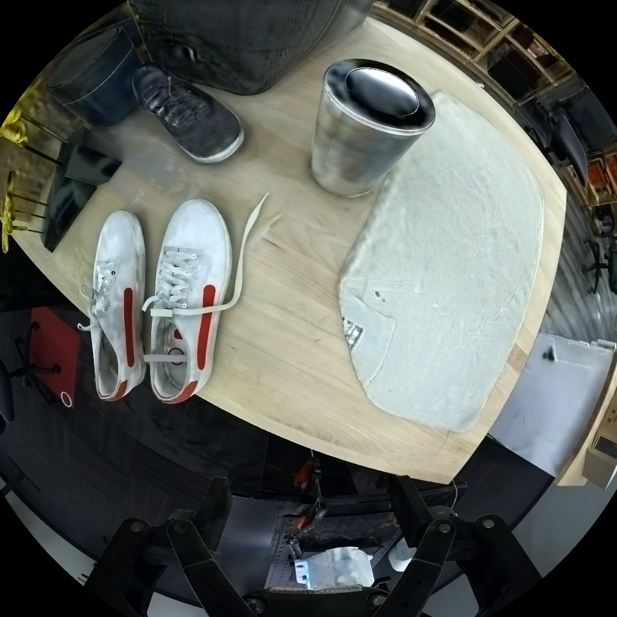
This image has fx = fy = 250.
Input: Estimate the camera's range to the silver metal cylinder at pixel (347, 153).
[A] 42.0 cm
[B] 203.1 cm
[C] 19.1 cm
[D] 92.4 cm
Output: [C] 19.1 cm
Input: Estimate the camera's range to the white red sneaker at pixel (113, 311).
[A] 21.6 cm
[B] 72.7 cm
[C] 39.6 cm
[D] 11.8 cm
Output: [A] 21.6 cm
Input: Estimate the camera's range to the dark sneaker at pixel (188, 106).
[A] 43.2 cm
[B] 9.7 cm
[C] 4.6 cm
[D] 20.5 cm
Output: [D] 20.5 cm
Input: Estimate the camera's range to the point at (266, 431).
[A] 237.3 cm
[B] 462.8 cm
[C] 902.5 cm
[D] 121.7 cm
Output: [D] 121.7 cm
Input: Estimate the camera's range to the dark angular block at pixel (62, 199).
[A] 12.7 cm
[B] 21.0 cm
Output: [B] 21.0 cm
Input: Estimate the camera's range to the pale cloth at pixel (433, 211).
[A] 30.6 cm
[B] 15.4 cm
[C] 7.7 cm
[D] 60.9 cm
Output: [A] 30.6 cm
